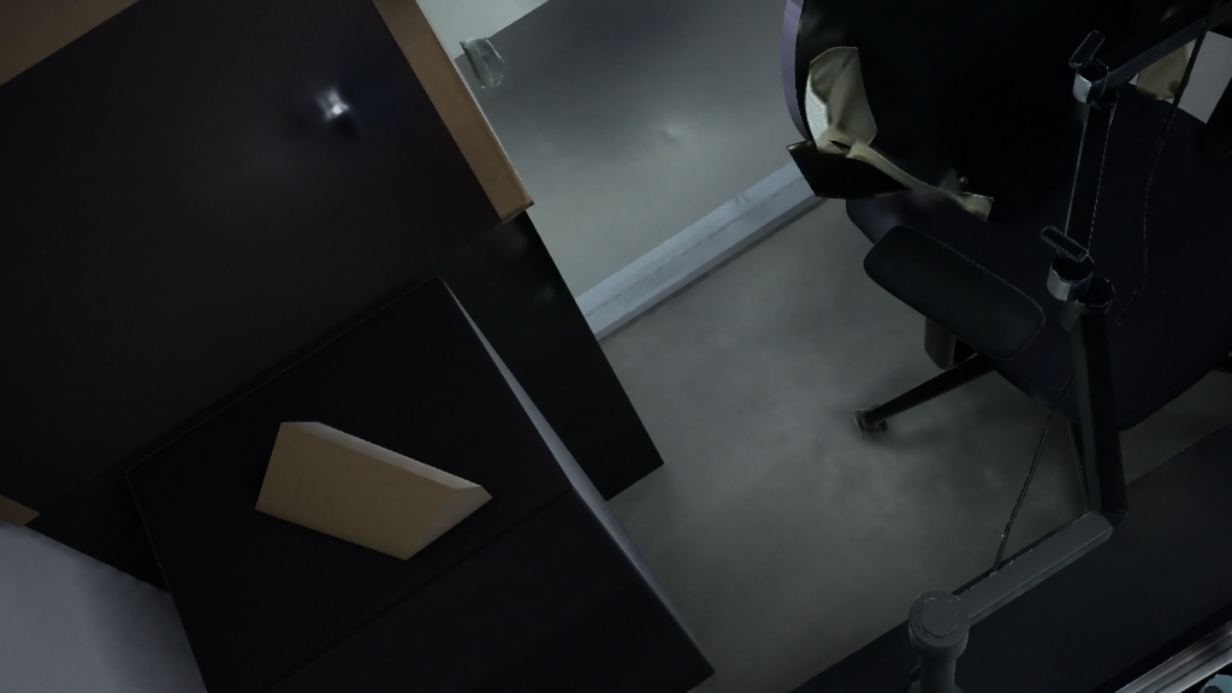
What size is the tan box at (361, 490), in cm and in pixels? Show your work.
True size: about 20.9 cm
Endpoints: (269, 460), (458, 523)
Size in pixels = sqrt((458 - 269)^2 + (523 - 460)^2) = 199 px
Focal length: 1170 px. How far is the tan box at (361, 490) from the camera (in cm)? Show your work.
Distance from the camera = focal length * true size / size in pixels = 1170 * 20.9 / 199 = 122.9 cm
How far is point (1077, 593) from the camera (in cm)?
110.4
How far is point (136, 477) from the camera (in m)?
1.368
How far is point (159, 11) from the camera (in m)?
1.024
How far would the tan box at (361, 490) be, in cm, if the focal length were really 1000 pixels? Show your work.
Distance from the camera = focal length * true size / size in pixels = 1000 * 20.9 / 199 = 105.0 cm
